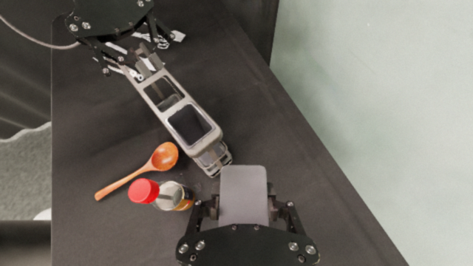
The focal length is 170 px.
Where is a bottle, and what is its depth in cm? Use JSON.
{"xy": [154, 191], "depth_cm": 21.8}
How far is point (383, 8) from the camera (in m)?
0.428
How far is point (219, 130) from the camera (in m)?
0.247
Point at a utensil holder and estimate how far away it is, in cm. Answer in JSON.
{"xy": [216, 135], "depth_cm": 24.4}
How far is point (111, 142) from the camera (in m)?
0.426
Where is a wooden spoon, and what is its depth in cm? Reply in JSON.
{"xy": [162, 157], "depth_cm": 40.0}
